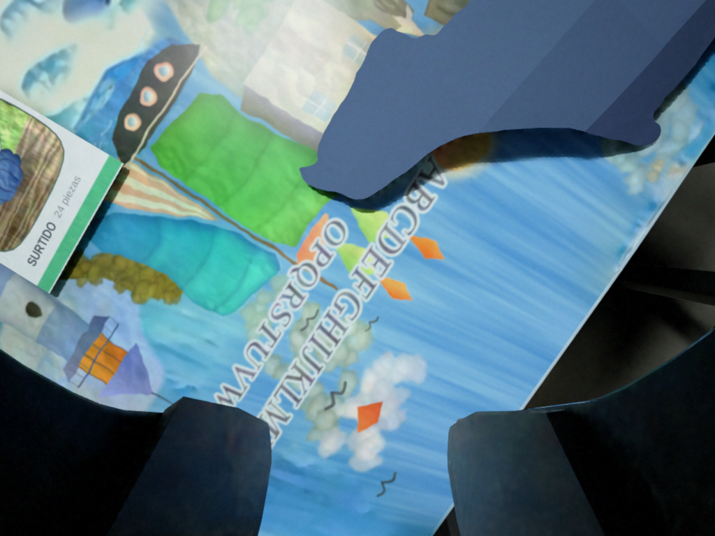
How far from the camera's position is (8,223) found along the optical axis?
0.28 m

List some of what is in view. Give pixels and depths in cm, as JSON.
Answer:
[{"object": "blue-grey cloth", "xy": [613, 70], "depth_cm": 24.5}]

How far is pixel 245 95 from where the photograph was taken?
10.92 inches

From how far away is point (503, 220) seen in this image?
0.908 feet

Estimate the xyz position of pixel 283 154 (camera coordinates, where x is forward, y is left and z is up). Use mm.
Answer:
(279, 42, 64)

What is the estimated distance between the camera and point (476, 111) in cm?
25.0

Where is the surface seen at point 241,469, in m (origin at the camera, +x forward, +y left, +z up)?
(0.083, 0.019, -0.034)

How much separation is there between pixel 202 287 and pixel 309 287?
0.06 metres

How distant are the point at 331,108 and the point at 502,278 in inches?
5.31

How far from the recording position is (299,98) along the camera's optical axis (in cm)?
27.7

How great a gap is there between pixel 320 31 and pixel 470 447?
0.25 m

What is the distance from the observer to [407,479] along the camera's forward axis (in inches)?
11.33

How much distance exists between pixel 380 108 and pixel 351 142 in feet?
0.08

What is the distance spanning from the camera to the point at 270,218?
281mm

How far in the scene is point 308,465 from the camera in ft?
0.95
